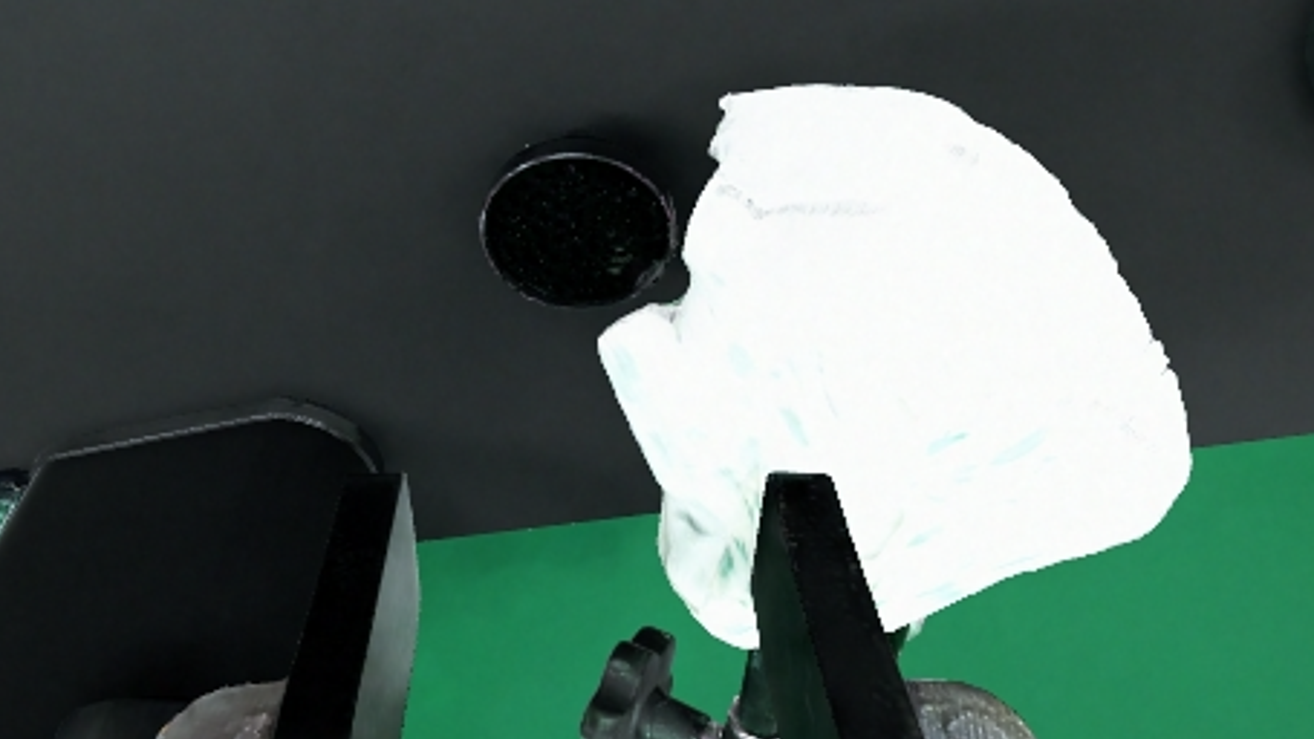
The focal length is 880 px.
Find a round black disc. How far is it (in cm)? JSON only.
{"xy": [561, 255], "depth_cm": 40.9}
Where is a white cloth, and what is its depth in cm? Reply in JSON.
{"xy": [948, 391], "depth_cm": 21.8}
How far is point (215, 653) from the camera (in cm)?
44.0
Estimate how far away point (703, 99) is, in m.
0.38
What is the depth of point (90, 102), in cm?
40.7
